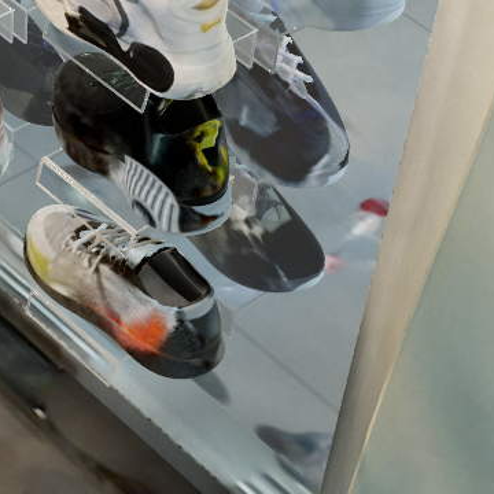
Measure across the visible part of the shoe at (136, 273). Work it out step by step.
True span ~ 10.3 cm
Endpoints: (97, 327), (163, 239)
Apparent span = sqrt((163 - 97)**2 + (327 - 239)**2) = 110 px
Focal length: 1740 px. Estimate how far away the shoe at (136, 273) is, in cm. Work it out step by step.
Distance from the camera = focal length * true span / apparent span = 1740 * 10.3 / 110 = 162.9 cm
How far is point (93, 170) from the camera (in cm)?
150.8
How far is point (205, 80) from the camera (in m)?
1.332
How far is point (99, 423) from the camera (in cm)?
183.3
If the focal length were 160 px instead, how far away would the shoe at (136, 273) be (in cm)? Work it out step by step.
Distance from the camera = focal length * true span / apparent span = 160 * 10.3 / 110 = 15.0 cm
